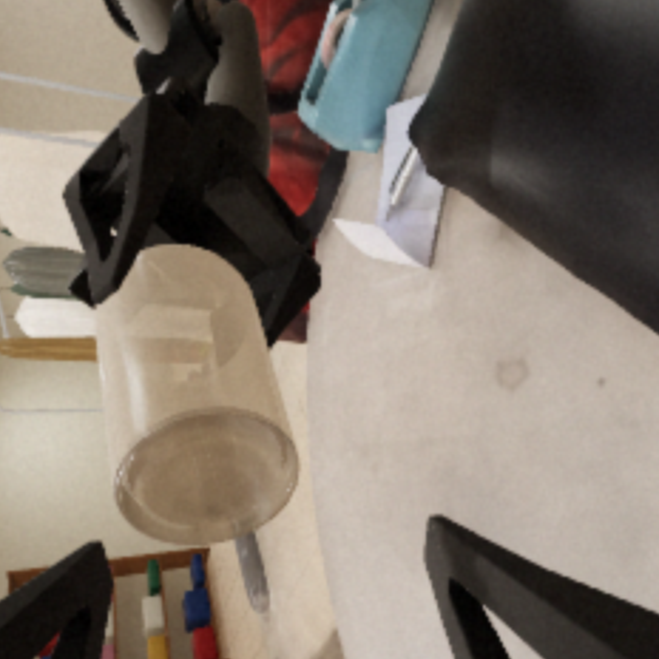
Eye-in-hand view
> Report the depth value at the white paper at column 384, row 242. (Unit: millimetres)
382
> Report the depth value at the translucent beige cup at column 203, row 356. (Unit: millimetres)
130
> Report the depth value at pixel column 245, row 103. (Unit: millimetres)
281
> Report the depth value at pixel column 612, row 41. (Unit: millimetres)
204
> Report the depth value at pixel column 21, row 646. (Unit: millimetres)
57
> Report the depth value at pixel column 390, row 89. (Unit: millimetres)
437
